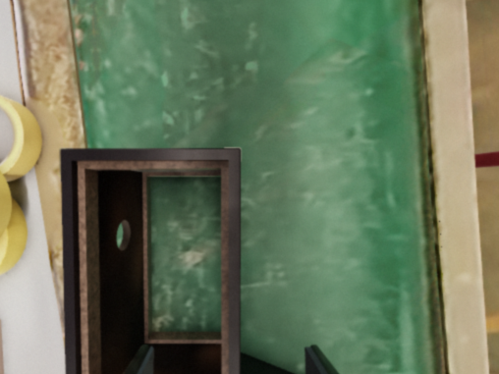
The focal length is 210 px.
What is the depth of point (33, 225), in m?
0.26
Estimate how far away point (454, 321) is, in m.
0.26
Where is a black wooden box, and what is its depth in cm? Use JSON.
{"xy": [94, 271], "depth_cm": 14.4}
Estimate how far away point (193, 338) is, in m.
0.25
